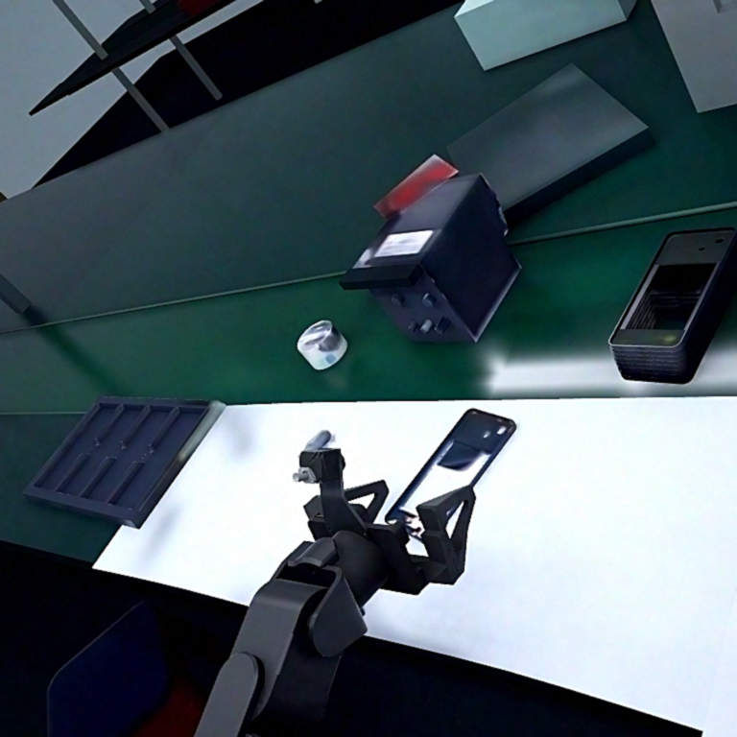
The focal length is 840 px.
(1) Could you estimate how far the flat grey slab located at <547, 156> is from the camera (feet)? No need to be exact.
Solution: approximately 4 feet
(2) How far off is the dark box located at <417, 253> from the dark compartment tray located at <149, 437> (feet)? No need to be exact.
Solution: approximately 2 feet
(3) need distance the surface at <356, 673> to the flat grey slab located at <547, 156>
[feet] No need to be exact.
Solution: approximately 4 feet
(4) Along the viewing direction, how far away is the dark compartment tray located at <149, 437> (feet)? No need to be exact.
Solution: approximately 5 feet
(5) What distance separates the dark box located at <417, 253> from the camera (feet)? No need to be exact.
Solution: approximately 3 feet
